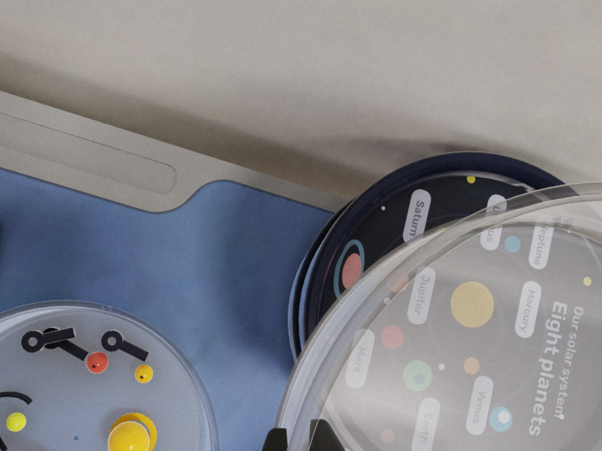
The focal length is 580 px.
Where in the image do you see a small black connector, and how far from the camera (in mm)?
(119, 345), 254 mm

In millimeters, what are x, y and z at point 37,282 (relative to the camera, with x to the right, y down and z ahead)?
(-120, 26, 258)

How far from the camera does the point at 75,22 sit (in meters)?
0.216

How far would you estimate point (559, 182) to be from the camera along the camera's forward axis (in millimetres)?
219

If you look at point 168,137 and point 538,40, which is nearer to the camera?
point 538,40

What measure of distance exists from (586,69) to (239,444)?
0.208 meters

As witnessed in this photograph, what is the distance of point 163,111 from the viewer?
0.980 ft

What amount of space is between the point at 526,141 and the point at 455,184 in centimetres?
2.8

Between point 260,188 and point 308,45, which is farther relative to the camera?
point 260,188

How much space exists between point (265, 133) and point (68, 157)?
9.4 centimetres

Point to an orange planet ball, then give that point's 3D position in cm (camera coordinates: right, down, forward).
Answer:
[131,446], at (-7.1, 9.3, 23.9)

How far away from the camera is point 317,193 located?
0.288m

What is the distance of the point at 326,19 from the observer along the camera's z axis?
166 millimetres

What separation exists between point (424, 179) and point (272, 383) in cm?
12.3

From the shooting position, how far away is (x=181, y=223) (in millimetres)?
273

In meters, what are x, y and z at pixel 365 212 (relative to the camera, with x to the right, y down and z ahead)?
(0.023, -0.005, 0.210)

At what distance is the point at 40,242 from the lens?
260mm

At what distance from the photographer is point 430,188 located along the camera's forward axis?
0.217 m
